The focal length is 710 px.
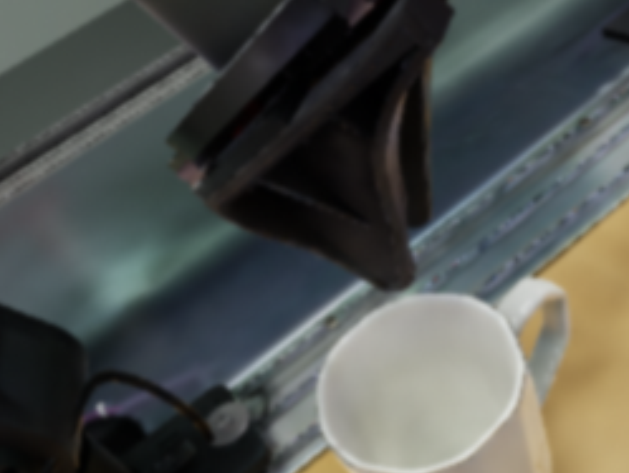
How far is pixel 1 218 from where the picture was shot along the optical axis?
2.523ft

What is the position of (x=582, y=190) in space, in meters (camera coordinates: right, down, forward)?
(0.183, -0.031, 0.470)

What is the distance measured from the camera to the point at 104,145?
80.5 centimetres

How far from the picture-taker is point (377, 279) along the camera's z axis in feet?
0.866

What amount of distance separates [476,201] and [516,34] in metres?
0.226

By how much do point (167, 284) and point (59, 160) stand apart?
12.88 inches

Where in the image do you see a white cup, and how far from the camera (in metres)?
(468, 403), 0.342 metres

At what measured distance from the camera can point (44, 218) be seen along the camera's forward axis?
73.3cm

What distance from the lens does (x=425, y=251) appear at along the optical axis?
1.635 feet

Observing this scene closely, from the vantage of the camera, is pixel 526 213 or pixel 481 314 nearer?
pixel 481 314

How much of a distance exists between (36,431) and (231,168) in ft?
0.530

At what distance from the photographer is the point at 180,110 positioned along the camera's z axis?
798mm

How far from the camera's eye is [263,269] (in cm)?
54.0

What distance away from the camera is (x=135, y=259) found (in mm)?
617

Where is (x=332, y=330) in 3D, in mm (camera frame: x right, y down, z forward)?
(13, 62, 469)

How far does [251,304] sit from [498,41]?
1.125 feet
